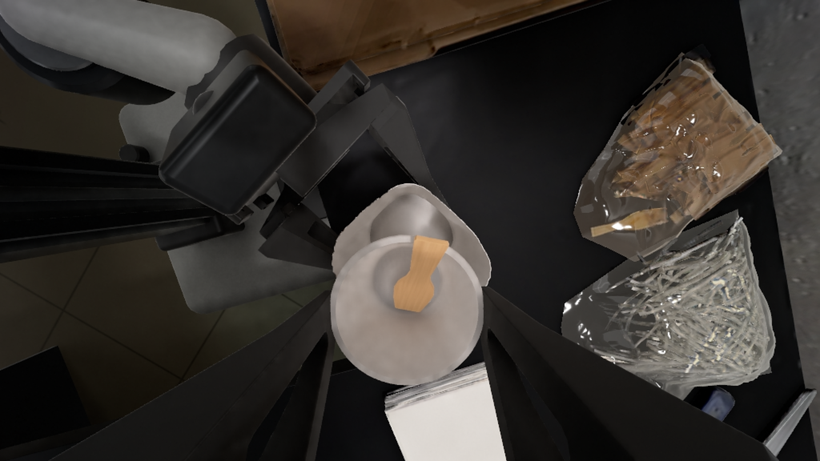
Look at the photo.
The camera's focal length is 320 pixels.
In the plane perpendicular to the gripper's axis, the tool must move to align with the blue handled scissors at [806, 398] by 339 mm to the right and 176 mm down.
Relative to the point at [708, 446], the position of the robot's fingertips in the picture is higher.
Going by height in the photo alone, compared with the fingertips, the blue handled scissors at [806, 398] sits lower.
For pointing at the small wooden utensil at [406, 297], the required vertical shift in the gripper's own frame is down.
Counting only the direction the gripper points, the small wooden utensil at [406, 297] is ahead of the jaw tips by 17 mm.
